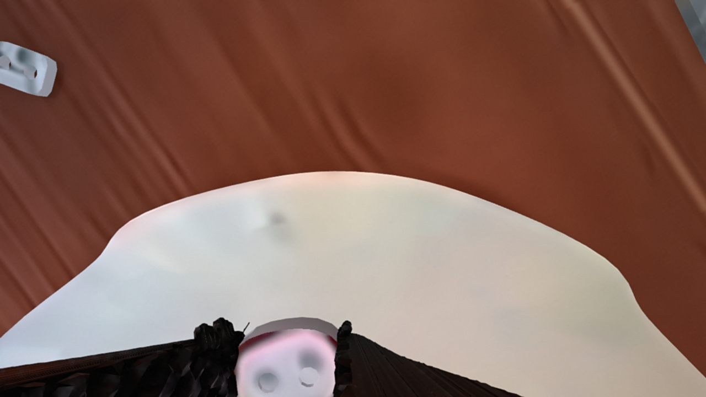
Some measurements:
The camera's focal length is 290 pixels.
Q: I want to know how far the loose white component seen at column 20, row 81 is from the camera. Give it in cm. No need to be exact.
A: ~9 centimeters
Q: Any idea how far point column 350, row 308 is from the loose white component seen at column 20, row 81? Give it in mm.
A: ~121 millimeters
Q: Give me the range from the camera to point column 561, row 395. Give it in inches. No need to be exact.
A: ~3 inches
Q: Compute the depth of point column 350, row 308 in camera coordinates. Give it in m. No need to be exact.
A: ~0.08 meters
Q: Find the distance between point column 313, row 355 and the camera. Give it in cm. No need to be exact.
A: ~6 centimeters
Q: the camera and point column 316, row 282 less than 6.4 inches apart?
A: Yes
